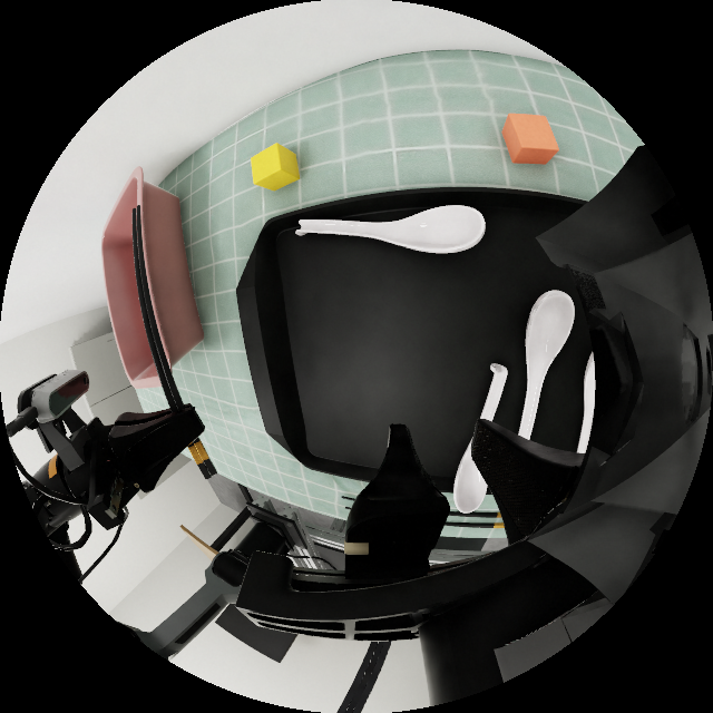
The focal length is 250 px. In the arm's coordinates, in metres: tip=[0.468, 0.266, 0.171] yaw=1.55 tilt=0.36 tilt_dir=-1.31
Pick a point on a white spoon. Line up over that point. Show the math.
White spoon: pixel (548, 309)
Spot straight below the gripper: (443, 372)
Error right in the image ≈ 0.078 m
Error up in the image ≈ 0.069 m
Image right, in the arm's axes = (cos(yaw), sin(yaw)) = (cos(1.55), sin(1.55)) = (0.021, 1.000)
Image up, in the arm's axes = (-sin(yaw), cos(yaw)) = (-1.000, 0.021)
Move = error right × image right + error up × image up = 0.078 × (0.021, 1.000) + 0.069 × (-1.000, 0.021) = (-0.067, 0.079) m
Target = tip + move = (0.468, 0.266) + (-0.067, 0.079) = (0.401, 0.345) m
Length of the move = √((-0.067)² + 0.079²) = 0.104 m
Lined up to begin with (within 0.02 m)? 0.104 ≥ 0.02, so no
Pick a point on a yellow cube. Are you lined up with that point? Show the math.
Yellow cube: pixel (265, 171)
Spot straight below the gripper: (443, 372)
Error right in the image ≈ -0.160 m
Error up in the image ≈ 0.178 m
Image right, in the arm's axes = (cos(yaw), sin(yaw)) = (cos(1.55), sin(1.55)) = (0.021, 1.000)
Image up, in the arm's axes = (-sin(yaw), cos(yaw)) = (-1.000, 0.021)
Move = error right × image right + error up × image up = -0.160 × (0.021, 1.000) + 0.178 × (-1.000, 0.021) = (-0.181, -0.156) m
Target = tip + move = (0.468, 0.266) + (-0.181, -0.156) = (0.287, 0.110) m
Length of the move = √((-0.181)² + (-0.156)²) = 0.239 m
Lined up (within 0.02 m)? 0.239 ≥ 0.02, so no
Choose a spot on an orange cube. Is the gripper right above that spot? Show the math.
Orange cube: pixel (534, 147)
Spot straight below the gripper: (443, 372)
Error right in the image ≈ 0.058 m
Error up in the image ≈ 0.189 m
Image right, in the arm's axes = (cos(yaw), sin(yaw)) = (cos(1.55), sin(1.55)) = (0.021, 1.000)
Image up, in the arm's axes = (-sin(yaw), cos(yaw)) = (-1.000, 0.021)
Move = error right × image right + error up × image up = 0.058 × (0.021, 1.000) + 0.189 × (-1.000, 0.021) = (-0.188, 0.062) m
Target = tip + move = (0.468, 0.266) + (-0.188, 0.062) = (0.280, 0.328) m
Length of the move = √((-0.188)² + 0.062²) = 0.198 m
Lined up (within 0.02 m)? 0.198 ≥ 0.02, so no
